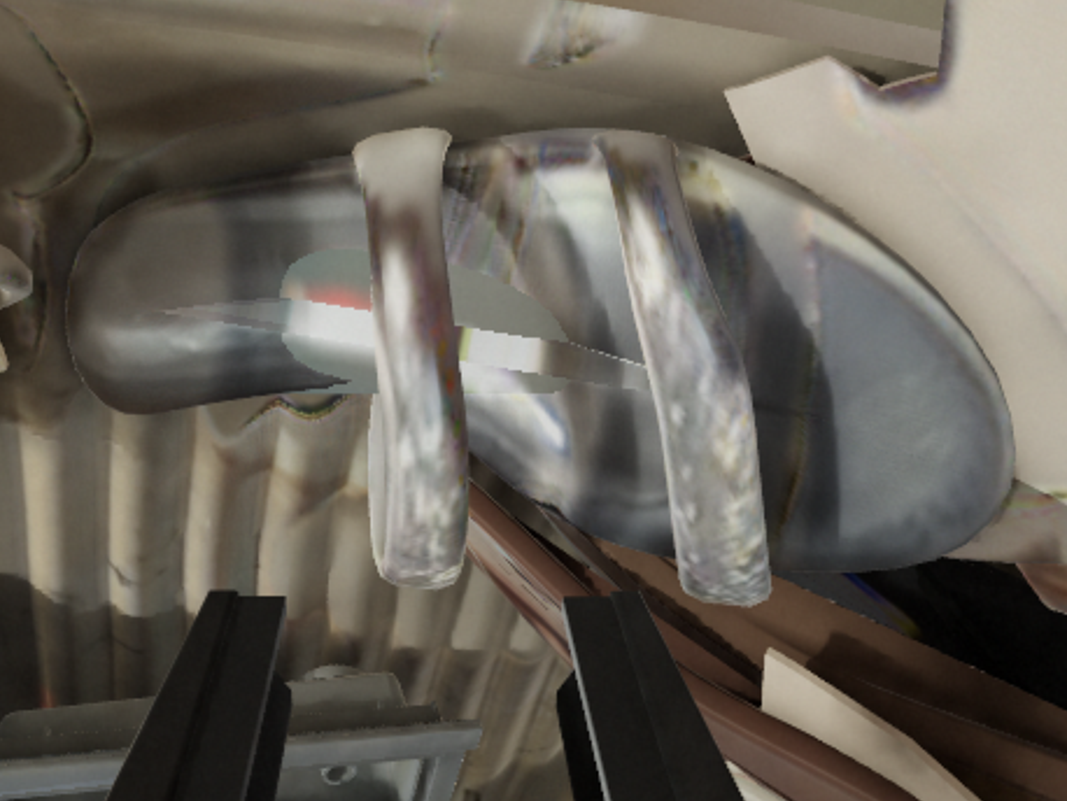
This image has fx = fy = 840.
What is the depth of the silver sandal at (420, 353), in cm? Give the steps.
Actual size ≈ 22.6 cm
Edges: (68, 335), (999, 383)
Size in the image = √((999 - 68)² + (383 - 335)²) = 932 px
Distance from the camera = focal length · actual size / size in the image = 840 · 22.6 / 932 = 20.4 cm
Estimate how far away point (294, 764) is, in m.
0.281
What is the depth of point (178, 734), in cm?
10.5
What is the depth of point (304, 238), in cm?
21.1
